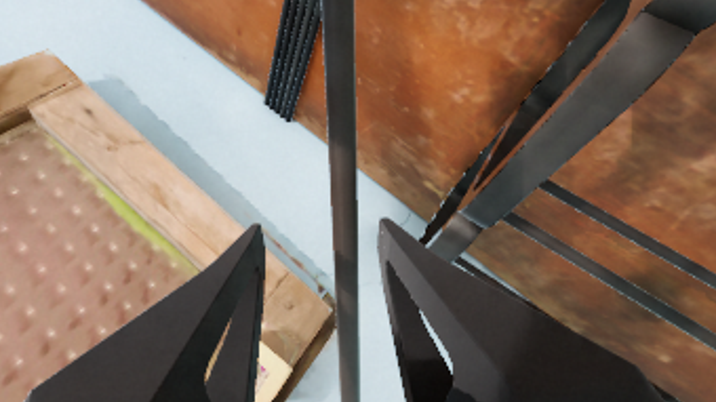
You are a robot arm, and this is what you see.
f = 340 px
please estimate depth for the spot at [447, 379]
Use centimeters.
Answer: Roughly 9.4 centimeters.
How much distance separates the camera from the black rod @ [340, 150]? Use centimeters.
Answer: Close to 11.5 centimeters.
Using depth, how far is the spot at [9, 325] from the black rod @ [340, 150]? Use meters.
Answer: approx 0.382 meters
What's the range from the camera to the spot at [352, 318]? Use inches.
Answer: Roughly 5.5 inches.
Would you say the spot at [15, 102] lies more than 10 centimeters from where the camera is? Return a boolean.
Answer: true
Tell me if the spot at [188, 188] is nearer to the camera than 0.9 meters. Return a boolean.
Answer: true
